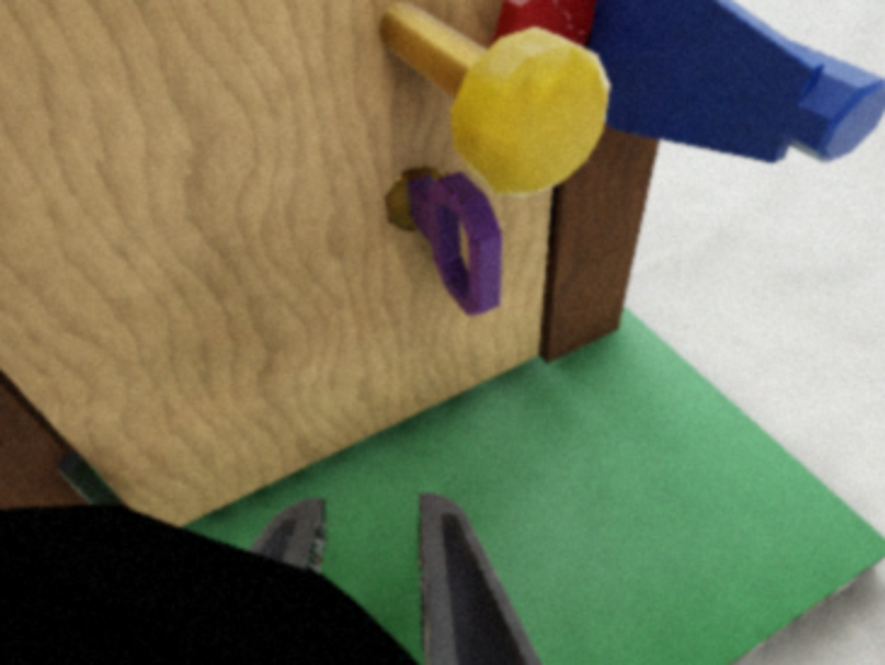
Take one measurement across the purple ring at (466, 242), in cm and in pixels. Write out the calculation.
Real size ≈ 3.3 cm
Endpoints: (435, 180), (498, 305)
Size in pixels = sqrt((498 - 435)^2 + (305 - 180)^2) = 140 px
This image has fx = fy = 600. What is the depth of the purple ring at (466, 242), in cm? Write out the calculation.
Depth = focal length * real size / size in pixels = 600 * 3.3 / 140 = 14.1 cm
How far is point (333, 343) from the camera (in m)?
0.178
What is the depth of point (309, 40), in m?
0.121
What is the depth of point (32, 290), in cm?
12.7
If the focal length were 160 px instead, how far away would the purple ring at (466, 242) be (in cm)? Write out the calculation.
Depth = focal length * real size / size in pixels = 160 * 3.3 / 140 = 3.8 cm
